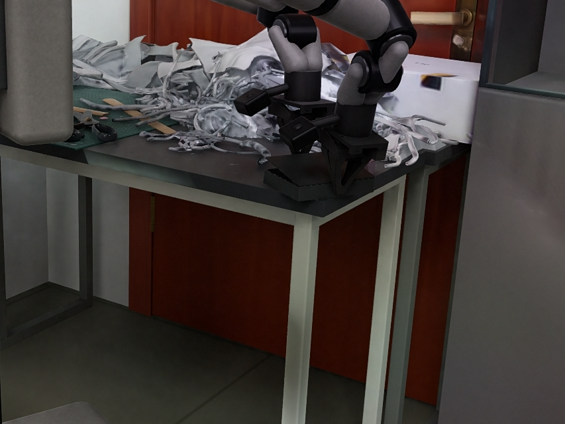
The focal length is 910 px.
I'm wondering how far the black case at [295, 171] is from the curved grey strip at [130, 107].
Approximately 0.59 m.
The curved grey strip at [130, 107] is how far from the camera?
Approximately 1.80 m.
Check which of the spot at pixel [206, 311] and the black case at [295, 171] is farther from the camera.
The spot at pixel [206, 311].
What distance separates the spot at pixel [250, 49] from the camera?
Approximately 1.82 m.
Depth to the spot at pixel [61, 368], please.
Approximately 2.34 m.
